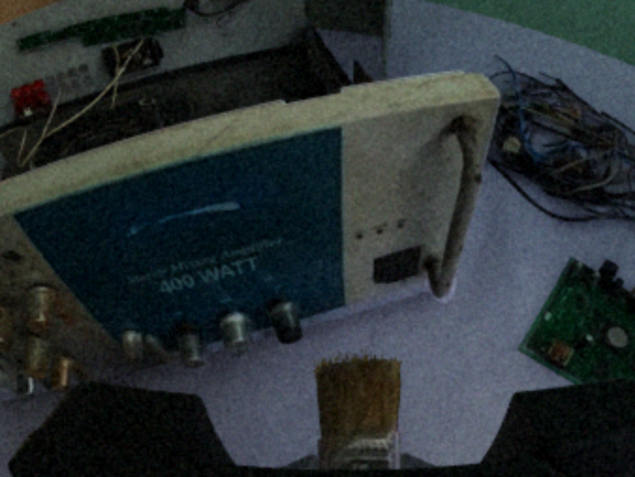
Question: how far in front of the tool tip is the green circuit board at [573, 322], along the approach
[inches]
Answer: 4 inches

Question: How far is the green circuit board at [573, 322] displaced sideways from the gripper fingers, in inches?
Answer: right 6 inches

